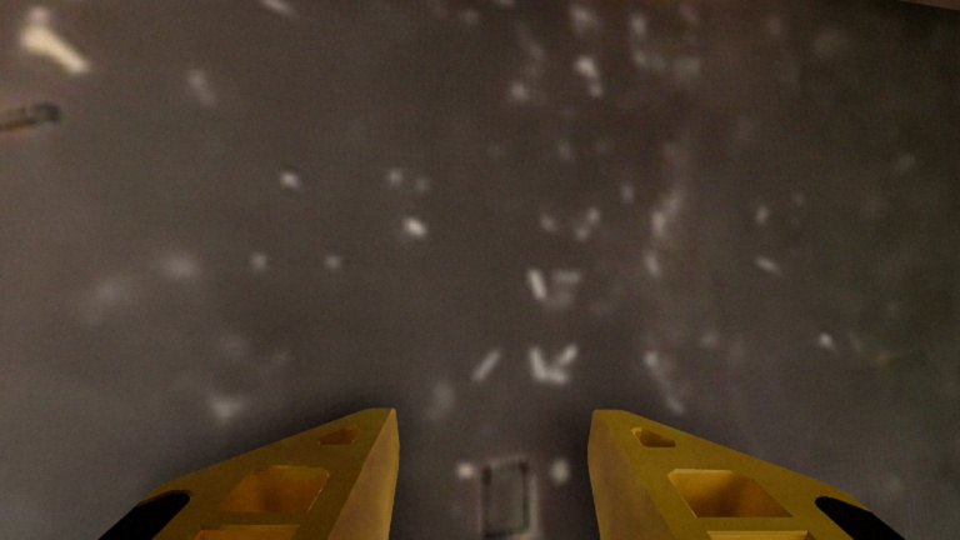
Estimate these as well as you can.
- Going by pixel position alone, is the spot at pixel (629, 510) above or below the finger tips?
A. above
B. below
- B
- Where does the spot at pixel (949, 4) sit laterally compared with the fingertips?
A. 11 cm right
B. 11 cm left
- A
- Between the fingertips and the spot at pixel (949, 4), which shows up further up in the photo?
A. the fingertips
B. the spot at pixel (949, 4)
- B
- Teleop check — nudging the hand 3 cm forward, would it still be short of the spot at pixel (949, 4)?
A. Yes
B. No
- A
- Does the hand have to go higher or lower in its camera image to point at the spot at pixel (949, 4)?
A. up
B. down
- A
